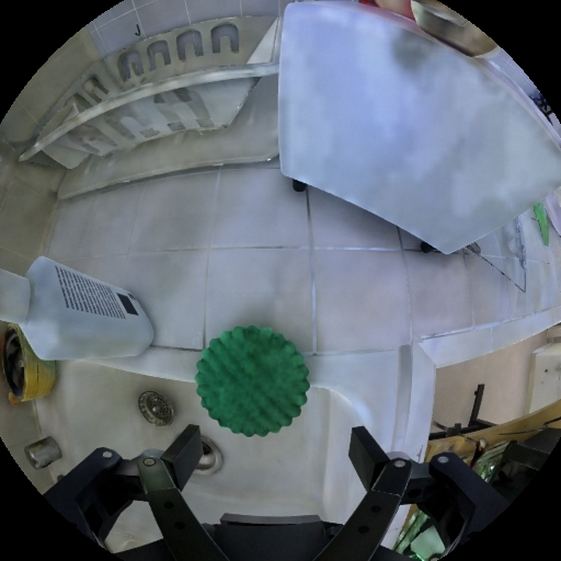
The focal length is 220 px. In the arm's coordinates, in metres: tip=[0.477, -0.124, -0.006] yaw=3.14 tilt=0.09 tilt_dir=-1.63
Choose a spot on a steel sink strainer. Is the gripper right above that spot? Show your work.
Steel sink strainer: at (158, 401)
Going straight down, the gripper lands at: (276, 411)
Error right in the image ≈ -0.245 m
Error up in the image ≈ -0.093 m (as if seen from straight overhead; perspective puts the point's pixel above the landing spot)
Image right, in the arm's axes = (cos(yaw), sin(yaw)) = (cos(3.14), sin(3.14)) = (-1.000, 0.002)
Image up, in the arm's axes = (-sin(yaw), cos(yaw)) = (-0.002, -1.000)
Move = error right × image right + error up × image up = -0.245 × (-1.000, 0.002) + (-0.093) × (-0.002, -1.000) = (0.245, 0.093) m
New position = tip + move = (0.477, -0.124) + (0.245, 0.093) = (0.722, -0.031) m
Distance to move = √(0.245² + 0.093²) = 0.262 m
Lined up (within 0.02 m)? 0.262 ≥ 0.02, so no
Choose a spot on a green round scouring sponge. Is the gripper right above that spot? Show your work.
Green round scouring sponge: at (256, 370)
Going straight down, the gripper lands at: (276, 411)
Error right in the image ≈ -0.015 m
Error up in the image ≈ 0.034 m
Image right, in the arm's axes = (cos(yaw), sin(yaw)) = (cos(3.14), sin(3.14)) = (-1.000, 0.002)
Image up, in the arm's axes = (-sin(yaw), cos(yaw)) = (-0.002, -1.000)
Move = error right × image right + error up × image up = -0.015 × (-1.000, 0.002) + 0.034 × (-0.002, -1.000) = (0.015, -0.034) m
New position = tip + move = (0.477, -0.124) + (0.015, -0.034) = (0.492, -0.158) m
Distance to move = √(0.015² + (-0.034)²) = 0.037 m
Lined up (within 0.02 m)? 0.037 ≥ 0.02, so no
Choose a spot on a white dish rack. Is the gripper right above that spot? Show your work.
White dish rack: at (112, 125)
Going straight down, the gripper lands at: (276, 411)
Error right in the image ≈ -0.220 m
Error up in the image ≈ 0.309 m
Image right, in the arm's axes = (cos(yaw), sin(yaw)) = (cos(3.14), sin(3.14)) = (-1.000, 0.002)
Image up, in the arm's axes = (-sin(yaw), cos(yaw)) = (-0.002, -1.000)
Move = error right × image right + error up × image up = -0.220 × (-1.000, 0.002) + 0.309 × (-0.002, -1.000) = (0.219, -0.309) m
New position = tip + move = (0.477, -0.124) + (0.219, -0.309) = (0.696, -0.433) m
Distance to move = √(0.219² + (-0.309)²) = 0.379 m
Lined up (within 0.02 m)? 0.379 ≥ 0.02, so no
